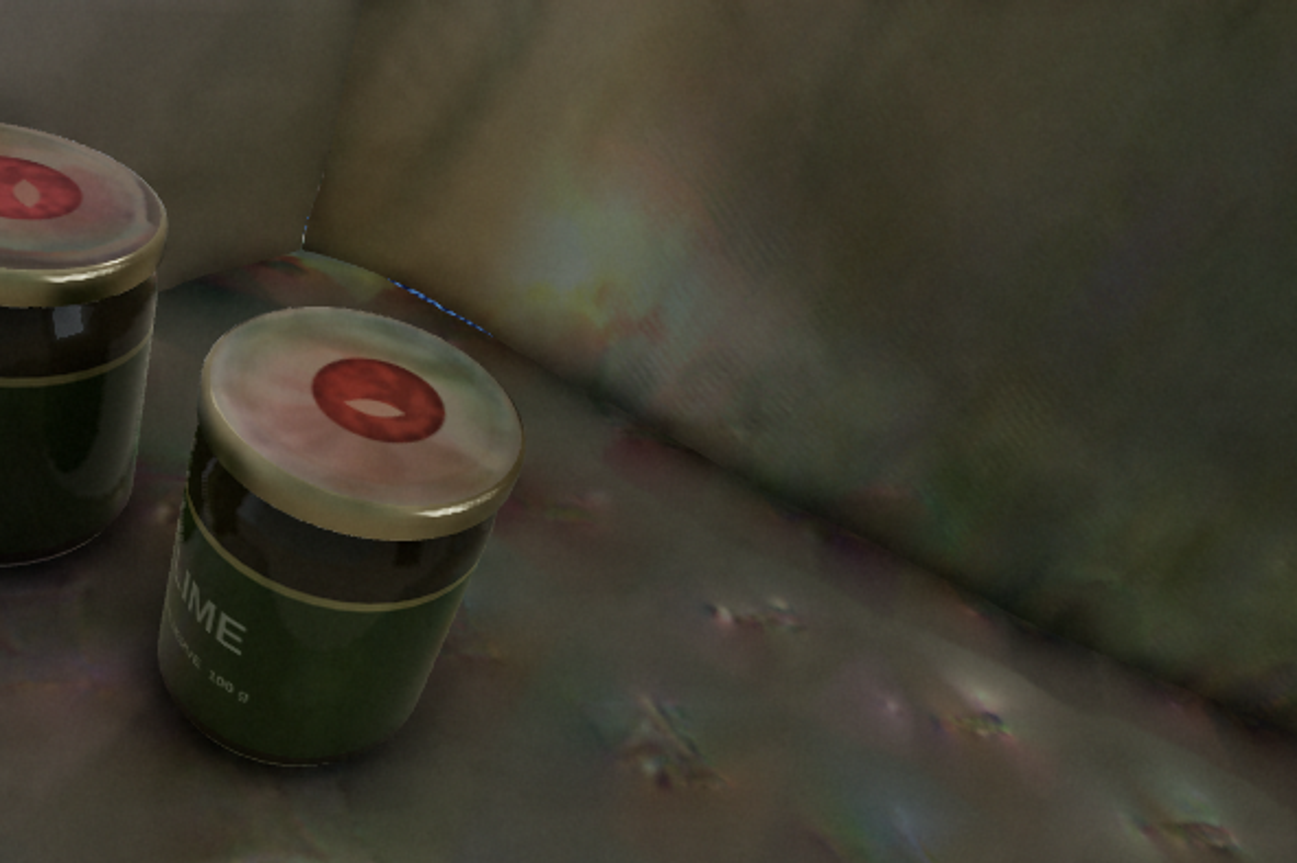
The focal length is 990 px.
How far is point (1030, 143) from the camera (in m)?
0.23
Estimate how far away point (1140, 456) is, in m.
0.25
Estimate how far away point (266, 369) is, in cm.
14.3
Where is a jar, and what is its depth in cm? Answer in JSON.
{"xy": [314, 642], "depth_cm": 14.4}
